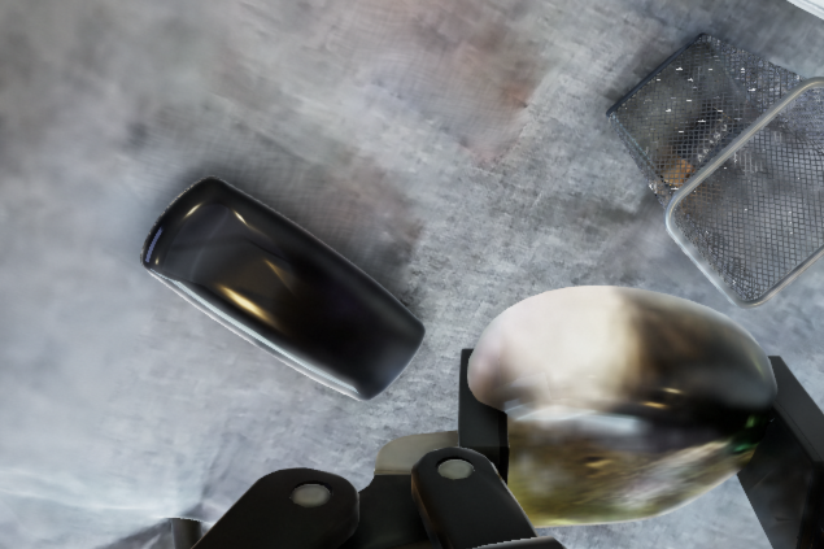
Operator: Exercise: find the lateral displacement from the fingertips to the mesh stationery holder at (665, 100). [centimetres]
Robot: 8.2 to the right
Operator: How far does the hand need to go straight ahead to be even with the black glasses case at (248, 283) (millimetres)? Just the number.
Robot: 266
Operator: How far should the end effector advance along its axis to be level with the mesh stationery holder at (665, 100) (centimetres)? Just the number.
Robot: 35.3
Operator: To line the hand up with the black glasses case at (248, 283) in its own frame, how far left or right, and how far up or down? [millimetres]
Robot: 134 to the left, then 77 down
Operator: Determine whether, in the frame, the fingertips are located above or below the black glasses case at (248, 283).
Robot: below
